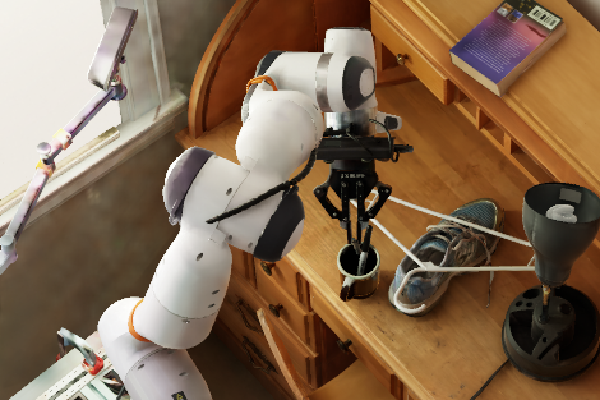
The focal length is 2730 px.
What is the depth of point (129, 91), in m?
4.730
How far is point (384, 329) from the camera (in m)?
4.678
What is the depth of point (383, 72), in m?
4.938
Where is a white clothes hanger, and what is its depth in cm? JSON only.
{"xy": [432, 267], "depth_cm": 462.2}
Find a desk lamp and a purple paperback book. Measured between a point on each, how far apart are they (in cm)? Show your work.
Desk lamp: pixel (552, 349), depth ~ 457.2 cm
Purple paperback book: pixel (540, 28), depth ~ 446.2 cm
Gap in the image plane ~ 53.1 cm
Depth gap = 457.2 - 446.2 = 11.0 cm
Straight-line distance = sqrt(gap in the image plane**2 + depth gap**2) = sqrt(53.1**2 + 11.0**2) = 54.2 cm
